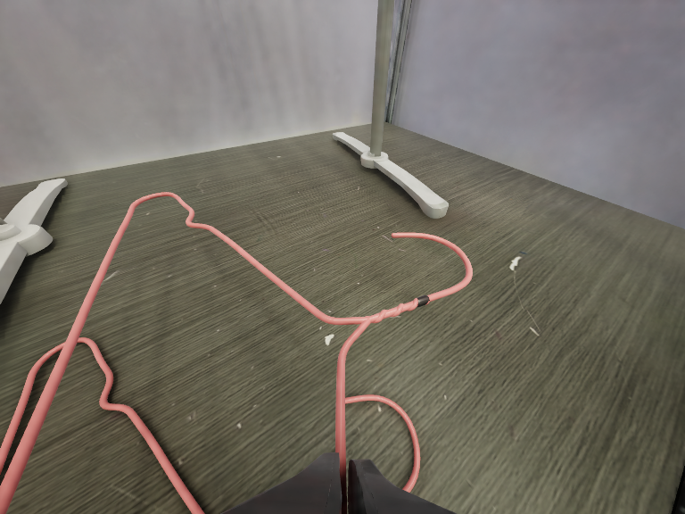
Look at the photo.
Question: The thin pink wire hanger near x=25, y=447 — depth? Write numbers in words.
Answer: Seventy-six millimetres.

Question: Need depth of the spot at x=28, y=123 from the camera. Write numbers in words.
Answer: Three hundred sixty-eight millimetres.

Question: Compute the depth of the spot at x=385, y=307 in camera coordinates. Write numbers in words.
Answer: Two hundred sixteen millimetres.

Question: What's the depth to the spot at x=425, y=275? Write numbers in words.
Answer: Two hundred forty-seven millimetres.

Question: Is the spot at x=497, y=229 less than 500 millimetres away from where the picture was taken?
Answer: Yes.

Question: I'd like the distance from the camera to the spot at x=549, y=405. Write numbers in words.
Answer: One hundred sixty-one millimetres.

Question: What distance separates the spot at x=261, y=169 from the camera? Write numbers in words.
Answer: Four hundred thirty-one millimetres.

